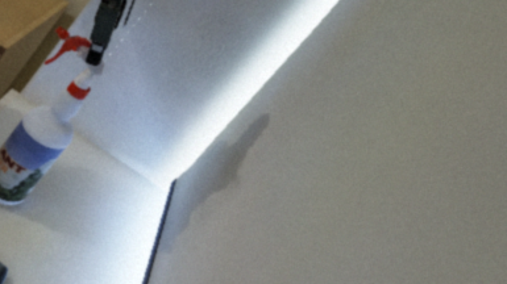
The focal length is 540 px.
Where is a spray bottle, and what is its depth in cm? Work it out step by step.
Location: (37, 130)
Opposite edges: (13, 131), (53, 162)
Apparent size = √((53 − 13)² + (162 − 131)²) = 51 px
Real size ≈ 8.2 cm
Distance from the camera = focal length × real size ÷ apparent size = 540 × 8.2 ÷ 51 = 86.8 cm
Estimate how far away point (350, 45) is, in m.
0.891
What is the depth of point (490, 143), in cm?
44.6
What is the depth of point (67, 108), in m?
0.876
